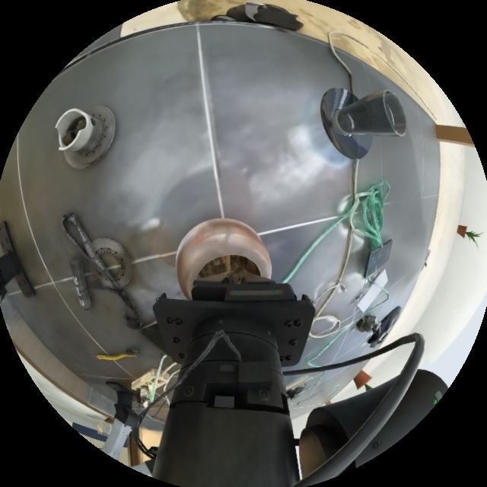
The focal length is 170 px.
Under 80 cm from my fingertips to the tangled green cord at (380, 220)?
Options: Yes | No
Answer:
Yes
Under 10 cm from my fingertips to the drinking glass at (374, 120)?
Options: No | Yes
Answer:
No
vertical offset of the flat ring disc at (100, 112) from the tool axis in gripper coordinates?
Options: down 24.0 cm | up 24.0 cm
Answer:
up 24.0 cm
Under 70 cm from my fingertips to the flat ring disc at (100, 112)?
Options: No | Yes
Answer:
Yes
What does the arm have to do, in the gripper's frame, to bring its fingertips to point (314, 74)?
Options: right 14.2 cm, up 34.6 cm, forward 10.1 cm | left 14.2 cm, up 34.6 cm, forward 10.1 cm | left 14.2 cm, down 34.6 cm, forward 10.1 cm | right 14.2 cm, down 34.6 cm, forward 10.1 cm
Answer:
right 14.2 cm, up 34.6 cm, forward 10.1 cm
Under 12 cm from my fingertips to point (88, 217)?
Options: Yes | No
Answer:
No
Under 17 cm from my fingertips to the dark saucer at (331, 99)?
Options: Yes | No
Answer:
No
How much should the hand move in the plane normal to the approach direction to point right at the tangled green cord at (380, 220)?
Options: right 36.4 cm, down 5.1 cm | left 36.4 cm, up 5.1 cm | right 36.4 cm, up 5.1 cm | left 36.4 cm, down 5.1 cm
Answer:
right 36.4 cm, up 5.1 cm
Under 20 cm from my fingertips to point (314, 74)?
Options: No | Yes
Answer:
No
